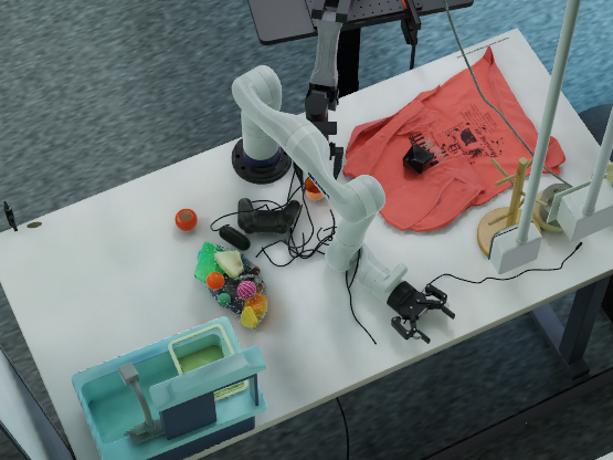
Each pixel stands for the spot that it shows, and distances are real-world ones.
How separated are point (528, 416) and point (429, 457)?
1.102ft

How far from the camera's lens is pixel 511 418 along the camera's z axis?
4324mm

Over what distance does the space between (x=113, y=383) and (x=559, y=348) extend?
4.998 ft

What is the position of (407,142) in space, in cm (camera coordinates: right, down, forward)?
(26.3, -23.0, 396.9)

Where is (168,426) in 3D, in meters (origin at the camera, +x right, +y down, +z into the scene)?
(-0.307, 0.435, 3.368)

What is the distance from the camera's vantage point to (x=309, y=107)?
3.773 metres

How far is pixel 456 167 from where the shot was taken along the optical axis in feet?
12.833

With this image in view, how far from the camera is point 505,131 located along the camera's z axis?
13.066ft

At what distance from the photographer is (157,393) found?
3.268m

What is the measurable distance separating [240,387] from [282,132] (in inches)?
23.80

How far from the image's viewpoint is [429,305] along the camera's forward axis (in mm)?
3693

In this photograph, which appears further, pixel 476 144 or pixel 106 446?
pixel 476 144

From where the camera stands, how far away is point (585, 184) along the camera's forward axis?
3462 mm

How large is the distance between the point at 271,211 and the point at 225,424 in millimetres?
612

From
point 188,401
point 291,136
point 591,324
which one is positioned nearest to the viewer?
point 188,401

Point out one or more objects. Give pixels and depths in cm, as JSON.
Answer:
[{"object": "black faceted block", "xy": [421, 155], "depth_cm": 388.7}, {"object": "blue toy sink", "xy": [154, 430], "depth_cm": 342.2}, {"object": "black game controller", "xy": [247, 220], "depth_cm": 378.9}]

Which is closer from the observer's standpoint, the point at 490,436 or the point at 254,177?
the point at 254,177

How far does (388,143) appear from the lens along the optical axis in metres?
3.958
